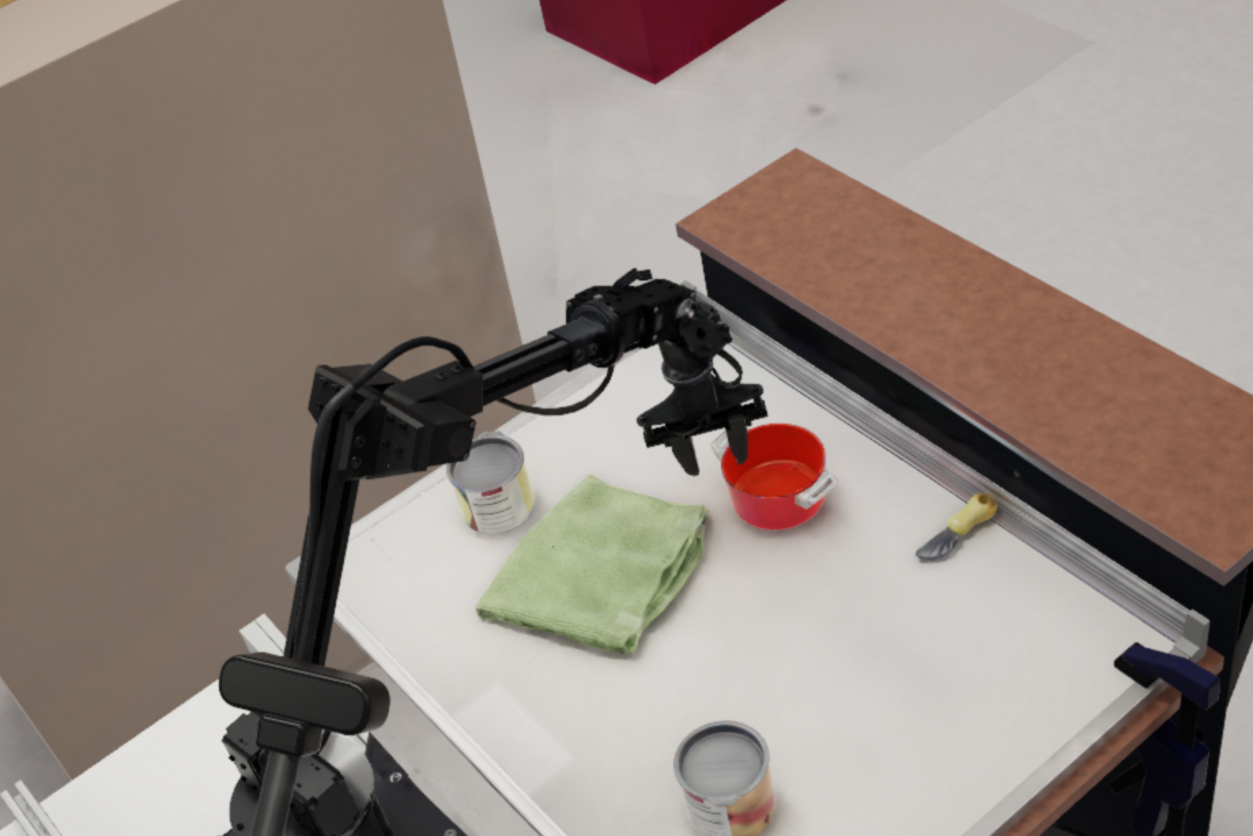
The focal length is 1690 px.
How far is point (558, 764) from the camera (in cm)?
127.6
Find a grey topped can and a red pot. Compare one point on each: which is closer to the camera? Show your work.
Grey topped can: at (753, 823), depth ≈ 119.4 cm
Red pot: at (793, 452), depth ≈ 144.8 cm
Comparison: 119.4 < 144.8
Closer: grey topped can
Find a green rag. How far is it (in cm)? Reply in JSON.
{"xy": [622, 558], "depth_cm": 138.5}
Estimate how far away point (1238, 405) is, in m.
1.306
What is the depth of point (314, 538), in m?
1.065
